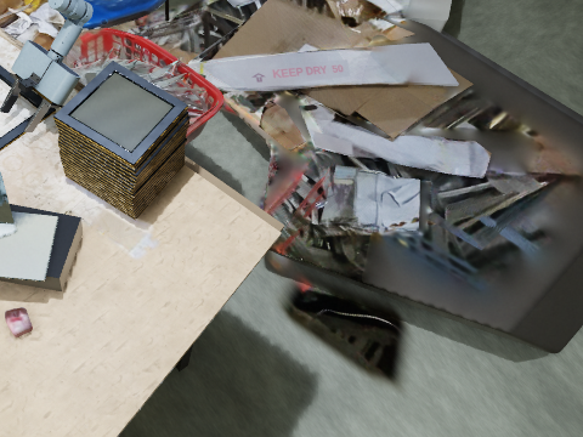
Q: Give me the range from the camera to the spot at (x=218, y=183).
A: 1.82 meters.
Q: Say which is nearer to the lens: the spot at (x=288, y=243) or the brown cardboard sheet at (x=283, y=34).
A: The spot at (x=288, y=243).
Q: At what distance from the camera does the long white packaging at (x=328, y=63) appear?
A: 2.98 meters.
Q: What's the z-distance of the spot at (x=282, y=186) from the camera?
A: 2.72 meters.
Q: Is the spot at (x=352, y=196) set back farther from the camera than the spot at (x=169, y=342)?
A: Yes.
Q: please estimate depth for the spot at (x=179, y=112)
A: 1.59 meters.
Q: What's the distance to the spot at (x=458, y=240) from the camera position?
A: 2.74 meters.
